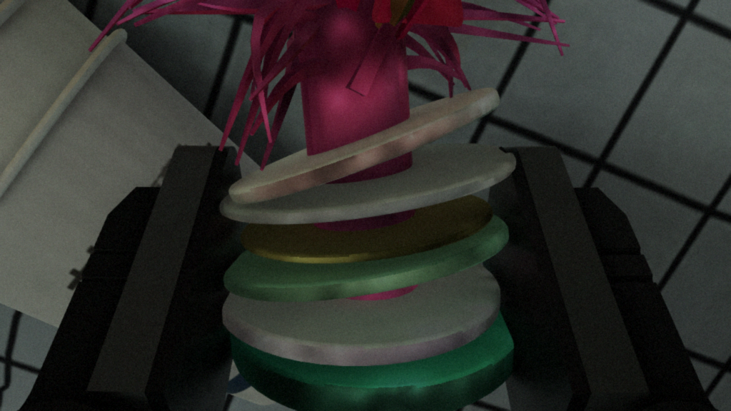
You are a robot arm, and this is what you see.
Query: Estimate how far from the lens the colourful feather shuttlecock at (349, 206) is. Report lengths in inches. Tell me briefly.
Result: 2.6 inches, roughly.
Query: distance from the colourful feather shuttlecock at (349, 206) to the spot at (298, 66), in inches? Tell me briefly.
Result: Roughly 0.7 inches in a straight line.
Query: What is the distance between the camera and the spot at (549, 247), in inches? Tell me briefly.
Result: About 2.7 inches.
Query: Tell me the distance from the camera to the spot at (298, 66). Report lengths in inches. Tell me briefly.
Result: 2.9 inches or so.
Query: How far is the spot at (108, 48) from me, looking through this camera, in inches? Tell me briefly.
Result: Depth: 5.9 inches.
